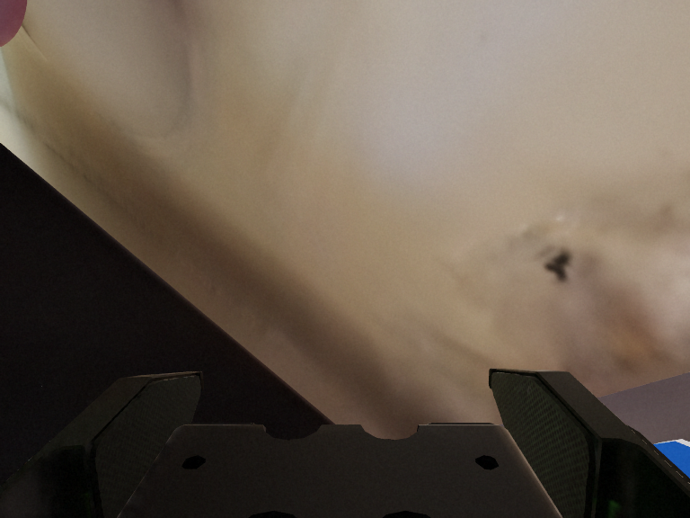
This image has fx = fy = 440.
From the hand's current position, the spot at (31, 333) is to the left.
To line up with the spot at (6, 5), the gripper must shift left.
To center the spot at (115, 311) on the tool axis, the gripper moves 23.0 cm to the left and 8.2 cm down.
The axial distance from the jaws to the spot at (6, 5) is 22.5 cm.
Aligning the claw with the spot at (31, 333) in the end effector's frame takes 29.0 cm to the left and 9.1 cm down.
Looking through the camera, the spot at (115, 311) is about 44.6 cm away.
